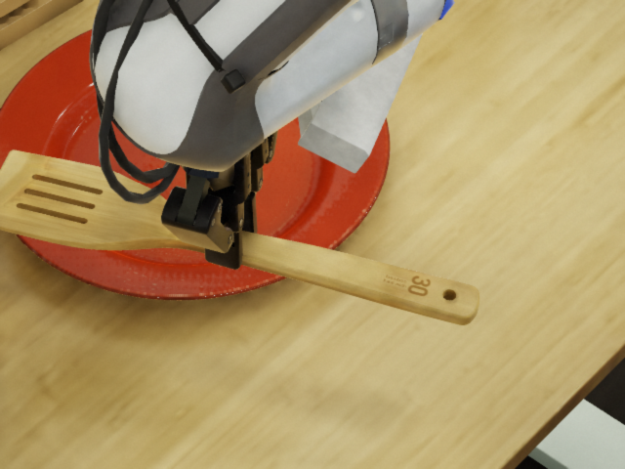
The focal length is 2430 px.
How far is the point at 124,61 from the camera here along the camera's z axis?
3.578 ft

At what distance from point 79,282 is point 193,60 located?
0.471 m

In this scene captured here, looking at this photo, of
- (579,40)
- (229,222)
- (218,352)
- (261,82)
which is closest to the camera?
(261,82)

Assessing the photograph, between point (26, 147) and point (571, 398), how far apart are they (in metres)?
0.390

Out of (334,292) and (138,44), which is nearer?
(138,44)

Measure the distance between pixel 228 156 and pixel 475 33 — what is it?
1.898 feet

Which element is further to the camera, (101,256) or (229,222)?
(101,256)

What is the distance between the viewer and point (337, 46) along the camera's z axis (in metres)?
1.112

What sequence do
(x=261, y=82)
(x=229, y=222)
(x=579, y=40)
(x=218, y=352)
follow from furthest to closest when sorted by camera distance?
(x=579, y=40), (x=218, y=352), (x=229, y=222), (x=261, y=82)

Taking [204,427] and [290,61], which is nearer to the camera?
[290,61]

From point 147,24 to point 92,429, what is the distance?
0.420 m

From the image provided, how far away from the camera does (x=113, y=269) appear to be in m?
1.493

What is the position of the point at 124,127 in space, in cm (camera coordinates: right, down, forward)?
(-8.7, -4.9, 112.1)

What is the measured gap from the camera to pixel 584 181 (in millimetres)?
1560

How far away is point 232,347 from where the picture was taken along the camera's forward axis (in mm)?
1475

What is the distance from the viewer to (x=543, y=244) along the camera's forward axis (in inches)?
60.03

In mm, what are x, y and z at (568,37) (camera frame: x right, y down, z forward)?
(174, -134, 1648)

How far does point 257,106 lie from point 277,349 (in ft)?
1.325

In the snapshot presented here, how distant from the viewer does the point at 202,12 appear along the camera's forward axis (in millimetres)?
1040

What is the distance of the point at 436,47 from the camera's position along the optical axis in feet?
5.395

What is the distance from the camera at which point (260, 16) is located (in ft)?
3.340

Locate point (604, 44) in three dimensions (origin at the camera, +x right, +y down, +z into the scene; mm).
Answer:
(198, -129, 1643)

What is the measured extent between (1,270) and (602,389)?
1064 mm
